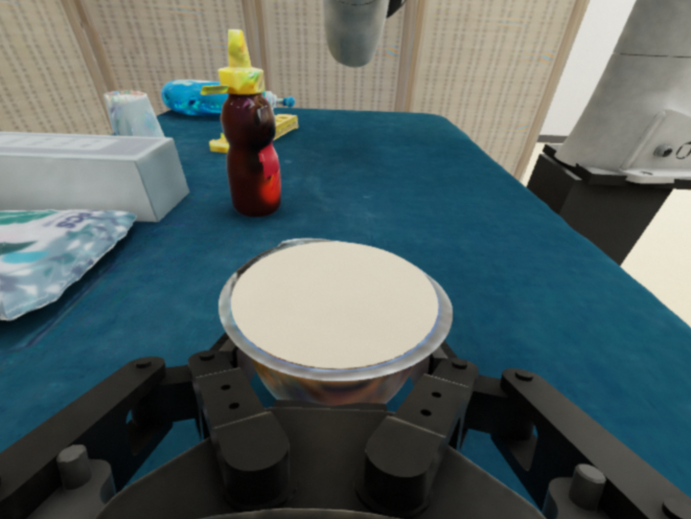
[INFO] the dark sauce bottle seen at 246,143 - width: 5cm
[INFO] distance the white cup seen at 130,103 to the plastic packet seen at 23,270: 30cm
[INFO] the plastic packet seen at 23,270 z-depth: 22cm
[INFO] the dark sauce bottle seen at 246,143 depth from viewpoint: 30cm
